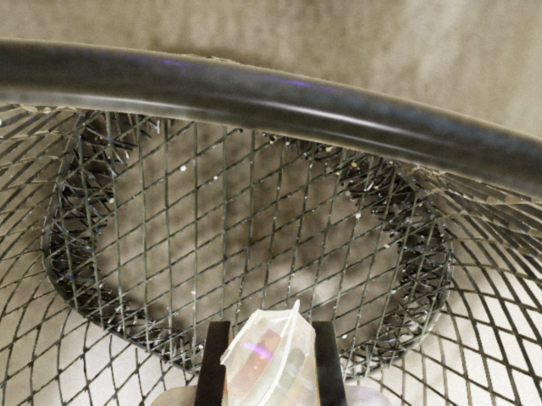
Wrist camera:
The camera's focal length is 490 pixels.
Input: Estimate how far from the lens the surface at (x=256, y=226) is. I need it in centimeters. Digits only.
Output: 15.5
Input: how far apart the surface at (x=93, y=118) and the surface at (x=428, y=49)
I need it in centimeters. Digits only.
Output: 9.1
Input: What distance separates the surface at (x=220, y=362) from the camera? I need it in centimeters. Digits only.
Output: 13.5
